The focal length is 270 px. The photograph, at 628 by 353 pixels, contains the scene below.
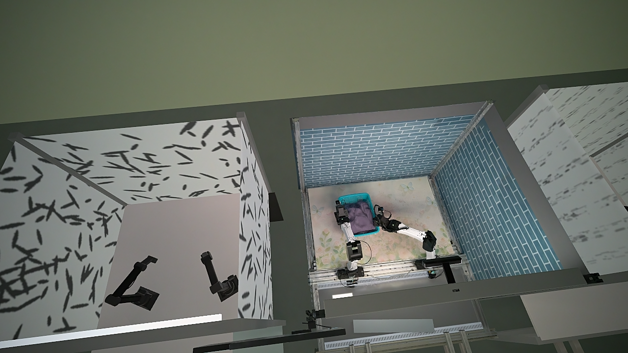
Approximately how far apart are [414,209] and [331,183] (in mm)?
745

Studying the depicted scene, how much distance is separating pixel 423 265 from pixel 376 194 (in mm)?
1180

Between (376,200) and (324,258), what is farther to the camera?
(376,200)

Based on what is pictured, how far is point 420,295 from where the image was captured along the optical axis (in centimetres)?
112.8

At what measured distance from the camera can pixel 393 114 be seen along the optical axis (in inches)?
66.00

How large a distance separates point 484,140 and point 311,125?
113.5cm

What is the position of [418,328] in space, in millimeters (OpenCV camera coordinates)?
(726, 1057, 1883)

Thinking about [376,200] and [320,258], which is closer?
[320,258]

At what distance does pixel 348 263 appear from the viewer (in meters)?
1.913

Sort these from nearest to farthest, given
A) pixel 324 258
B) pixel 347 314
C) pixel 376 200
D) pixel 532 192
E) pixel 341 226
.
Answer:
pixel 347 314 < pixel 532 192 < pixel 341 226 < pixel 324 258 < pixel 376 200

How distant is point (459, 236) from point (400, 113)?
3.887 feet

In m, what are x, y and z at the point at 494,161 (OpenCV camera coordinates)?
(1.129, -0.097, 1.694)

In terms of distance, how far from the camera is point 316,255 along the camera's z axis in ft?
6.988

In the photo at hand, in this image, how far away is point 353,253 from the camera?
1.722 meters

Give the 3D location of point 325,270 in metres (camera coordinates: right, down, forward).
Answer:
(0.090, 0.729, 2.100)

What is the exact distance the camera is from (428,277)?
6.860 ft

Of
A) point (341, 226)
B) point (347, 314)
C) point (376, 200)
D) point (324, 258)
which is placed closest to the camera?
point (347, 314)

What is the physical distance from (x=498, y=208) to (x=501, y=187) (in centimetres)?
14.3

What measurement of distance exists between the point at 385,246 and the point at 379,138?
0.870 meters

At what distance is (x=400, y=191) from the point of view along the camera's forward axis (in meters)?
2.388

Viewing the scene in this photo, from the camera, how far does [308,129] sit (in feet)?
5.648

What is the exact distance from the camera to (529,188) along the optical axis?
1453mm

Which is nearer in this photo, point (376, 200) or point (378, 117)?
point (378, 117)
